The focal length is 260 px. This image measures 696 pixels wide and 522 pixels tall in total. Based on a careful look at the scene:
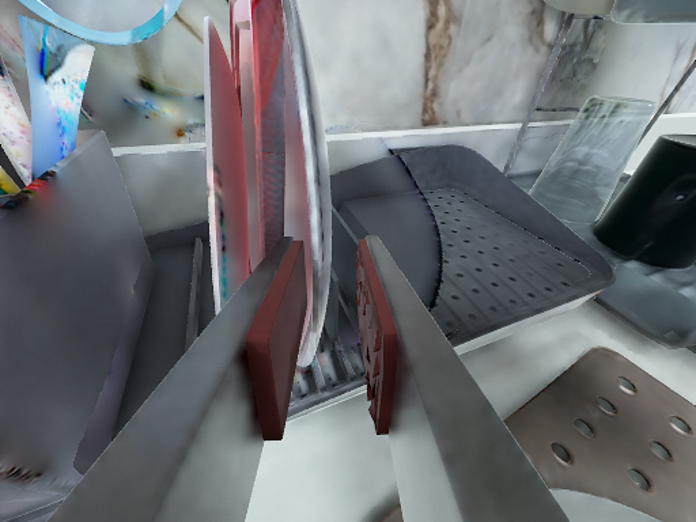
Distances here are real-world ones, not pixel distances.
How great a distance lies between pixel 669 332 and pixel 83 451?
37.5cm

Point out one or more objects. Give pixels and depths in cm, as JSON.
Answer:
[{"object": "clear glass", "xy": [608, 131], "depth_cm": 28.0}]

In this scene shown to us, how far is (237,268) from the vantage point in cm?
8.6

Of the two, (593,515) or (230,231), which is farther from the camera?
(593,515)

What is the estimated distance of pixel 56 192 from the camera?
0.133 m

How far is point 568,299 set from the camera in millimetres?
192

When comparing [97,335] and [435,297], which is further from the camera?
[435,297]

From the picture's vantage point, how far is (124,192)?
0.696ft

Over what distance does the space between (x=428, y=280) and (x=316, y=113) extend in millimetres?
170

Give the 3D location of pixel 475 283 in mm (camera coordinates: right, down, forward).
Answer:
(101, 18, 210)

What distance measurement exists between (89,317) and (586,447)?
287 millimetres

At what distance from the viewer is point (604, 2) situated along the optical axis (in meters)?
0.213

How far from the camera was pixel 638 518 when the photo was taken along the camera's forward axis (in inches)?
4.66

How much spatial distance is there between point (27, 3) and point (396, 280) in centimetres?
25.5

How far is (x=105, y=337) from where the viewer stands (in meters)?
0.152

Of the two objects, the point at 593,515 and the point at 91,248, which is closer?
the point at 593,515

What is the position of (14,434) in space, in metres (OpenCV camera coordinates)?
(-0.115, 0.060, 0.091)

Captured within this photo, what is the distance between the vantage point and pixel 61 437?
0.362 ft
